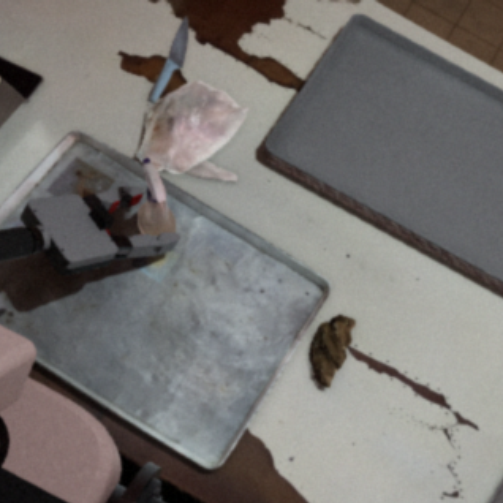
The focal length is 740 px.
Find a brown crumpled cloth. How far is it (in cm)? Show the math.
Position in the image: (325, 366)
Endpoints: (317, 382), (340, 315)
Size in pixels = √((340 - 317)² + (382 - 315)²) = 71 px
True size ≈ 15.1 cm
Distance = focal length · true size / size in pixels = 740 · 15.1 / 71 = 157.4 cm
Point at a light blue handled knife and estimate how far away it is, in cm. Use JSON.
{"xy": [179, 59], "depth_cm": 169.6}
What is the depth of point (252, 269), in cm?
153.4
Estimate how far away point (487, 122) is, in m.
1.741
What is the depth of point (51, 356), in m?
1.398
